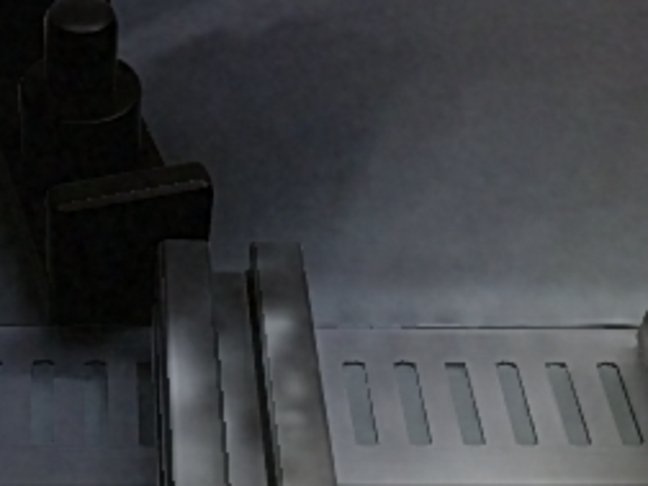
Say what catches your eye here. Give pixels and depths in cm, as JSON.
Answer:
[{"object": "holder", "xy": [60, 199], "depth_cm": 27.6}]

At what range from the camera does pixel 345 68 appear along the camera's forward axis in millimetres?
380

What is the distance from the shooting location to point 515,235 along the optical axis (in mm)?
340

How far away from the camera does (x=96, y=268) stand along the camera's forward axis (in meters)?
0.288

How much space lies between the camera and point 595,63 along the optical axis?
15.55 inches

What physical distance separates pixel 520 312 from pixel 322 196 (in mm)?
56

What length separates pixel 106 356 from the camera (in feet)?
0.972

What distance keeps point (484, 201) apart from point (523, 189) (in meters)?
0.012

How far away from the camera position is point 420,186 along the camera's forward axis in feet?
1.144

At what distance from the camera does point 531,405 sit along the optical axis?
0.303 meters

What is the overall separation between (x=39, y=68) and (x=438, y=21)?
0.434 ft

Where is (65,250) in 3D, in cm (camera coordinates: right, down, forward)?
(-5.3, 0.2, 28.1)

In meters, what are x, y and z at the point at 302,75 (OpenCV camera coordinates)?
(-0.006, -0.044, 0.375)

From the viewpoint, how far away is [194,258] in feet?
0.912
